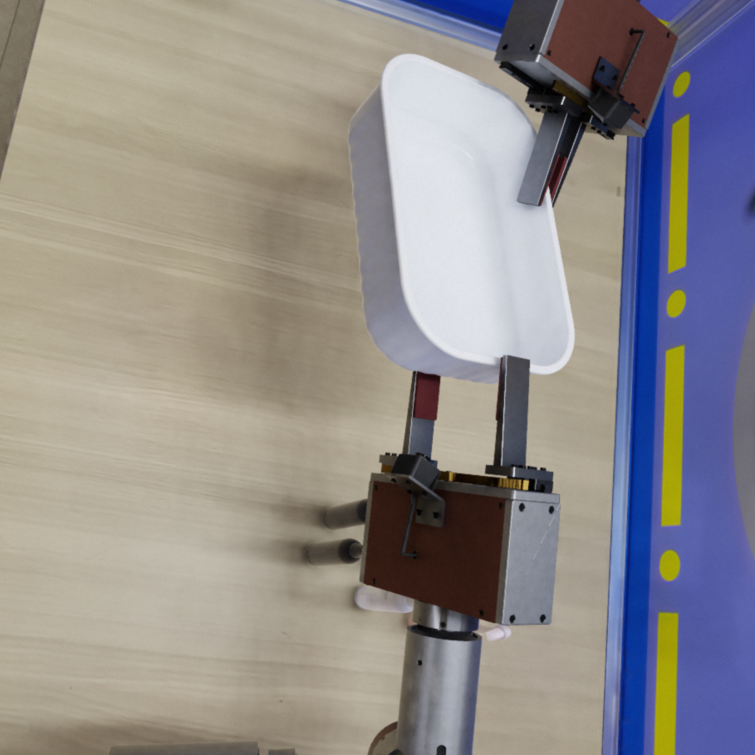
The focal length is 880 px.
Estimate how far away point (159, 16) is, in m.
1.017
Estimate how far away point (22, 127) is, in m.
0.939
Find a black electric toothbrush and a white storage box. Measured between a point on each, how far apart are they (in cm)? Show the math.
Black electric toothbrush: at (357, 510), depth ≈ 83.5 cm
White storage box: at (460, 267), depth ≈ 69.9 cm
Difference across the image ≈ 22.8 cm
Depth difference = 83.5 − 69.9 = 13.6 cm
Distance = √(difference across the image² + depth difference²) = √(22.8² + 13.6²) = 26.5 cm
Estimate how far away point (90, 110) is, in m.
0.966
